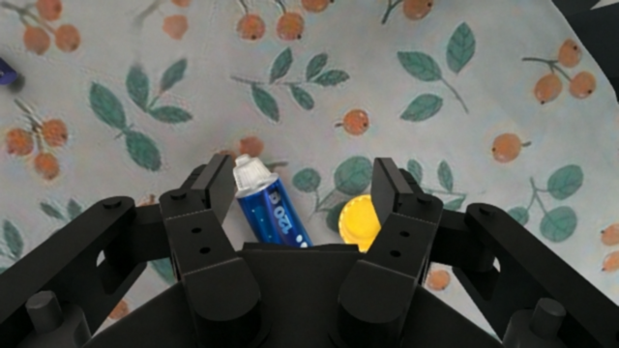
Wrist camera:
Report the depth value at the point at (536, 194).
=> 0.290 m
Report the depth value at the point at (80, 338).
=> 0.074 m
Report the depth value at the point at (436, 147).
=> 0.279 m
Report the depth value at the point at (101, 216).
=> 0.099 m
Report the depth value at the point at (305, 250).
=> 0.089 m
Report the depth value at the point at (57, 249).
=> 0.084 m
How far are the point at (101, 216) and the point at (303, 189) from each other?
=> 0.195 m
